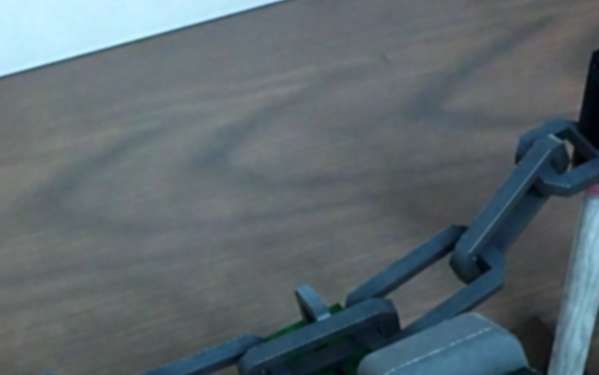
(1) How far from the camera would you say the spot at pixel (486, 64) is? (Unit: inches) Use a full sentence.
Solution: Relative to the camera, the spot at pixel (486, 64) sits at a depth of 32 inches.
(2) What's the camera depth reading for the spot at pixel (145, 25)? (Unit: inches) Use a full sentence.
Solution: In camera coordinates, the spot at pixel (145, 25) has a depth of 32 inches.
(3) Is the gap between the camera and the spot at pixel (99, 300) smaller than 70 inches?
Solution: yes
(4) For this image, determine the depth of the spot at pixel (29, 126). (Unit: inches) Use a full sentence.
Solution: The spot at pixel (29, 126) has a depth from the camera of 31 inches.
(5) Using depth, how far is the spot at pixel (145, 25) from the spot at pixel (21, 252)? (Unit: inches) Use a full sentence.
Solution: The vector from the spot at pixel (145, 25) to the spot at pixel (21, 252) has a length of 6 inches.
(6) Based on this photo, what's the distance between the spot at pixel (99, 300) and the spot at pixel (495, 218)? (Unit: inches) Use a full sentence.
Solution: The vector from the spot at pixel (99, 300) to the spot at pixel (495, 218) has a length of 10 inches.
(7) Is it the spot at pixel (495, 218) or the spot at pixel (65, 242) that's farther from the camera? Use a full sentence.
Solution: Out of the spot at pixel (495, 218) and the spot at pixel (65, 242), the one further from the camera is the spot at pixel (65, 242).
